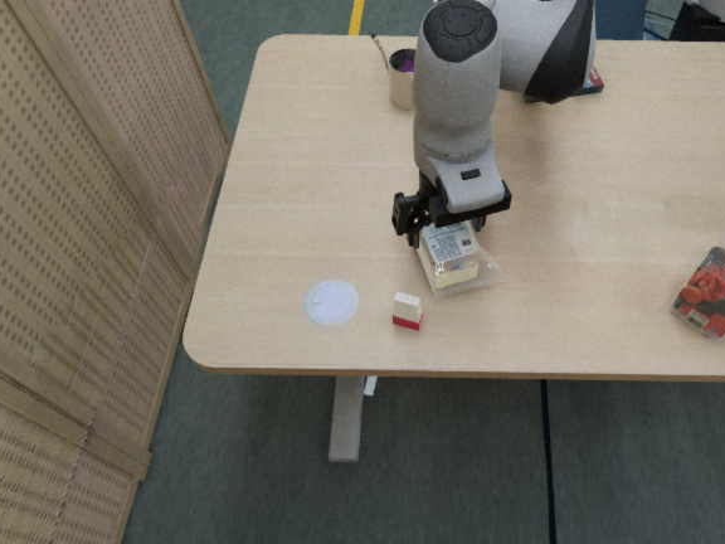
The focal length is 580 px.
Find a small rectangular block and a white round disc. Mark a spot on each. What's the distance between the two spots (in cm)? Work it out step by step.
Small rectangular block: at (410, 319), depth ≈ 78.3 cm
White round disc: at (334, 300), depth ≈ 82.5 cm
Difference across the image ≈ 11.2 cm
Depth difference = 82.5 − 78.3 = 4.2 cm
Straight-line distance = √(difference across the image² + depth difference²) = √(11.2² + 4.2²) = 12.0 cm
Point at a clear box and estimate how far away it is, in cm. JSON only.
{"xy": [713, 290], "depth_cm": 73.9}
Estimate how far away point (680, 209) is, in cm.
92.2
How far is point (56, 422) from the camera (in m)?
1.046
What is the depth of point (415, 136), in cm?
63.9
